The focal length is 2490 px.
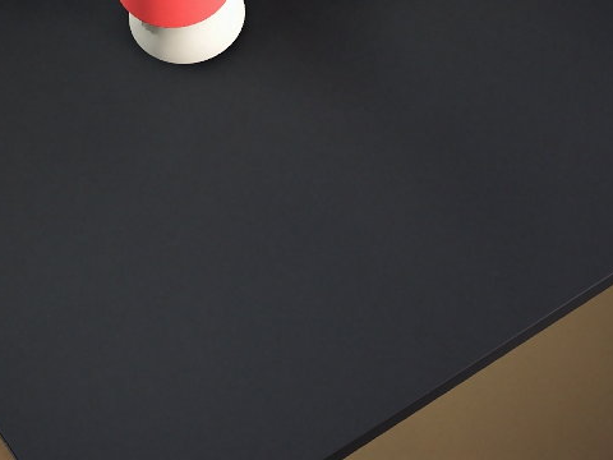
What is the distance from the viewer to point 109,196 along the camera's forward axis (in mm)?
1819

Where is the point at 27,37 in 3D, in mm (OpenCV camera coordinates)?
(-212, -146, 1892)

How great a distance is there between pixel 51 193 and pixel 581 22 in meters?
0.415

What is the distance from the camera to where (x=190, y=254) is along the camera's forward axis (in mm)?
1790

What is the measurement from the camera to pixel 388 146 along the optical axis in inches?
71.76

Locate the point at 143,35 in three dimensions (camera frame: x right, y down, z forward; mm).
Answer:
(-121, -145, 1860)

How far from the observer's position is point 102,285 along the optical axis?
5.851 ft

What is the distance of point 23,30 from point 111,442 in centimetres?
35.4

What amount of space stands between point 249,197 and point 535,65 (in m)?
0.236

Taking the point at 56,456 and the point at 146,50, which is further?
the point at 146,50

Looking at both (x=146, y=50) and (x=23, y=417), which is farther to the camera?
(x=146, y=50)

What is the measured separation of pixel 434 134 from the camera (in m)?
1.825

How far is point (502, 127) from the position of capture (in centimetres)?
182.4

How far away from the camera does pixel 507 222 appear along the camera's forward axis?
1785 millimetres

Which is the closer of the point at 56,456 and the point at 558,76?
the point at 56,456

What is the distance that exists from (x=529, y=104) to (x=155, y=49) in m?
0.282

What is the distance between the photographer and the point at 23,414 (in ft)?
5.702

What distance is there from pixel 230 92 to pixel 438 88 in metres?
0.155

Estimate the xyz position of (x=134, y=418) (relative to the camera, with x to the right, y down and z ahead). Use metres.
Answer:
(-0.119, 0.131, 1.730)

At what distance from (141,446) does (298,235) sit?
0.639 feet

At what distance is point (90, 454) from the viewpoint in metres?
1.720
